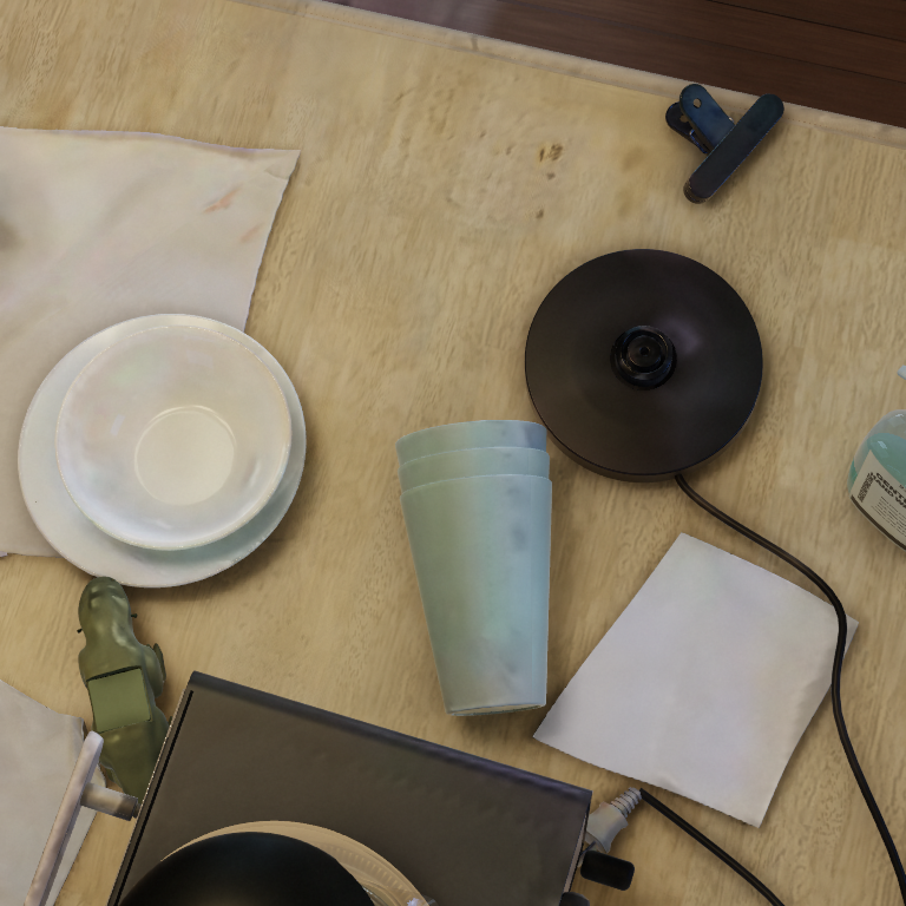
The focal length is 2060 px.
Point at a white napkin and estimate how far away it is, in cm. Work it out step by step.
Position in the image: (760, 660)
Opposite edges: (645, 783), (754, 565)
Span in the image = sqrt((754 - 645)^2 + (783 - 565)^2) = 244 px
Real span: about 14.4 cm
Depth = focal length * real span / span in the image = 2060 * 14.4 / 244 = 121.6 cm
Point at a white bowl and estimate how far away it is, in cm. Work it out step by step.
Position in the image: (125, 442)
Opposite edges: (89, 521), (257, 353)
Span in the image = sqrt((257 - 89)^2 + (521 - 353)^2) = 238 px
Real span: about 13.8 cm
Depth = focal length * real span / span in the image = 2060 * 13.8 / 238 = 119.4 cm
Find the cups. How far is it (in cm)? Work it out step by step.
Position in the image: (506, 434)
Opposite edges: (395, 447), (545, 432)
Span in the image = sqrt((545 - 395)^2 + (447 - 432)^2) = 151 px
Real span: about 8.7 cm
Depth = focal length * real span / span in the image = 2060 * 8.7 / 151 = 118.7 cm
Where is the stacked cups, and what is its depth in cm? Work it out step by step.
Position in the image: (485, 629)
Opposite edges: (474, 476), (491, 713)
Span in the image = sqrt((491 - 474)^2 + (713 - 476)^2) = 238 px
Real span: about 13.1 cm
Depth = focal length * real span / span in the image = 2060 * 13.1 / 238 = 113.4 cm
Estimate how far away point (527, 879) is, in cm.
95.8
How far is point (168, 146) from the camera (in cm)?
131.1
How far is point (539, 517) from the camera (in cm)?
116.0
